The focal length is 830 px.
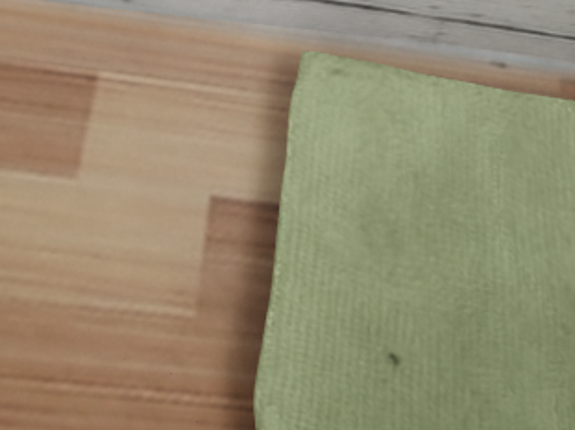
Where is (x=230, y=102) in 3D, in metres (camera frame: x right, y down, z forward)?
(-0.014, -0.028, 0.212)

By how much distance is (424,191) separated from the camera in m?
0.196

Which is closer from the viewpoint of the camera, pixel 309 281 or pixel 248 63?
pixel 309 281

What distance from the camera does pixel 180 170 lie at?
202 mm

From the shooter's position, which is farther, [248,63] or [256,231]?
[248,63]

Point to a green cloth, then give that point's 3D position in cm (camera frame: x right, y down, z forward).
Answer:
[572,251], at (6.8, 0.9, 19.3)

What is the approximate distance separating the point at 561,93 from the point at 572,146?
2.4 centimetres

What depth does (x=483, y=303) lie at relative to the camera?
0.185m

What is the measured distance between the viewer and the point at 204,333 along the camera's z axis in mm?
184

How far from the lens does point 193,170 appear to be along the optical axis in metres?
0.202

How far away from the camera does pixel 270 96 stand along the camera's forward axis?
0.214 m

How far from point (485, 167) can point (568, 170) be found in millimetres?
21

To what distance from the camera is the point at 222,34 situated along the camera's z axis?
0.221 meters

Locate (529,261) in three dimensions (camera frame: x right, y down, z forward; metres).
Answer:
(0.057, 0.011, 0.191)

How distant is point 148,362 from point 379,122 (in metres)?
0.079

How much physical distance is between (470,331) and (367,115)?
0.192 ft

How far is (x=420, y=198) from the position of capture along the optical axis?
195mm
